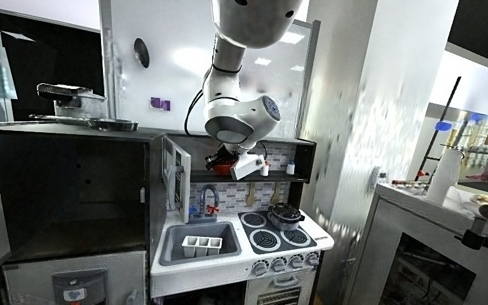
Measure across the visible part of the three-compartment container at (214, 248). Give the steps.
Real size ≈ 12.5 cm
Edge pixels: (183, 246), (219, 248)
Size in the image = √((219 - 183)² + (248 - 246)²) = 36 px
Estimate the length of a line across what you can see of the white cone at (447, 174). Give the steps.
Real size ≈ 20.3 cm
Edge pixels: (433, 201), (460, 150)
Size in the image = √((460 - 433)² + (201 - 150)²) = 58 px
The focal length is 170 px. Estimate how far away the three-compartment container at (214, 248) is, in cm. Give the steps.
Depth = focal length · real size / size in the image = 170 · 12.5 / 36 = 59.0 cm
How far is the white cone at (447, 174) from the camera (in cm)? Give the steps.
Depth = focal length · real size / size in the image = 170 · 20.3 / 58 = 59.5 cm
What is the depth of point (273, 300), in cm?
64.6
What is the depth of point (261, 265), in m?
0.56
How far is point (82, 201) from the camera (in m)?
0.62
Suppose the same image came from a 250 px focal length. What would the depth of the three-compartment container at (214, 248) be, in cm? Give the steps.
Depth = focal length · real size / size in the image = 250 · 12.5 / 36 = 86.8 cm
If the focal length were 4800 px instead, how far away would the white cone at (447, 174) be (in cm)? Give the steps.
Depth = focal length · real size / size in the image = 4800 · 20.3 / 58 = 1680.0 cm
